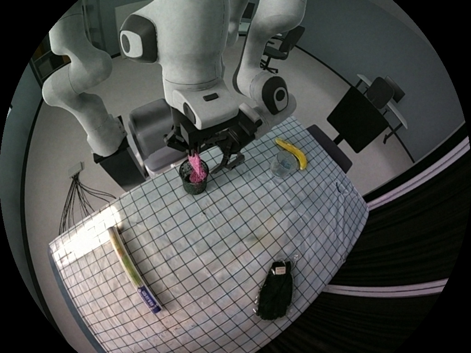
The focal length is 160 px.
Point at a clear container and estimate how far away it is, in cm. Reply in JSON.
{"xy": [280, 171], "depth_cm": 59.4}
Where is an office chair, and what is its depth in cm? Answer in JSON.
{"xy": [353, 113], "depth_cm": 98.7}
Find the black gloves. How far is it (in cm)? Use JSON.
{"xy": [281, 281], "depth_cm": 43.7}
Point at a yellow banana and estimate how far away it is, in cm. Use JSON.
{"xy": [304, 162], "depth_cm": 67.1}
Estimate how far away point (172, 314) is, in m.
0.34
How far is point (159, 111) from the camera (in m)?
0.64
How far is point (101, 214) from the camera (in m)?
0.43
